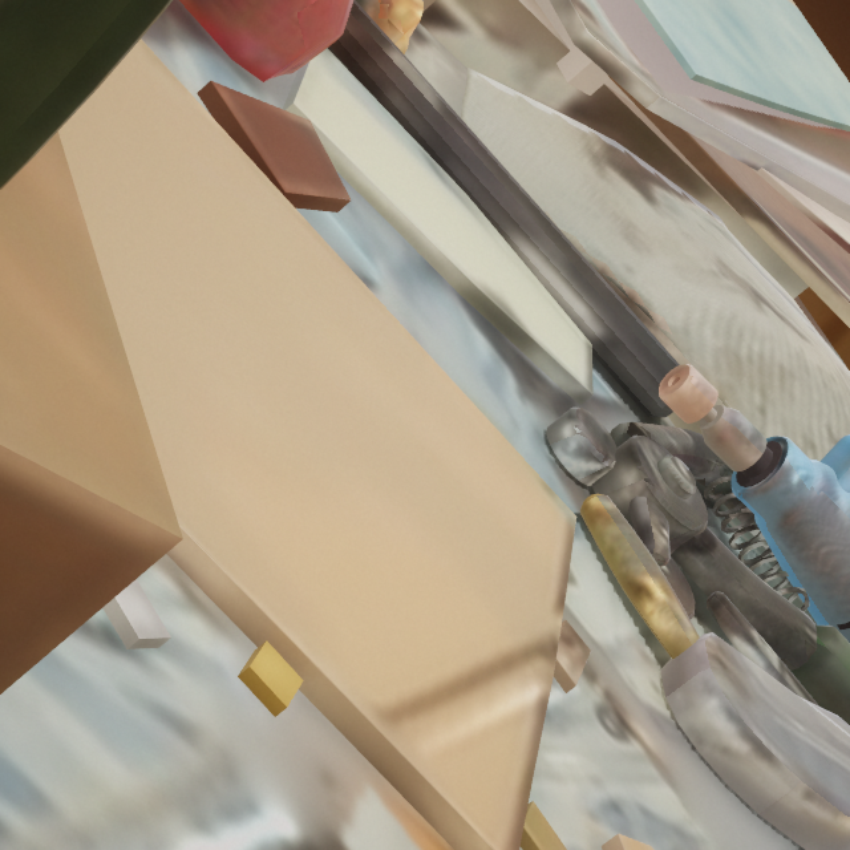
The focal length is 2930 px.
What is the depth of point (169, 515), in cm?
30.2
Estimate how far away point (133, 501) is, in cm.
29.8
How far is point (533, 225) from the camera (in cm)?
68.0
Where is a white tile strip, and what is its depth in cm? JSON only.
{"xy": [391, 162], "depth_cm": 65.4}
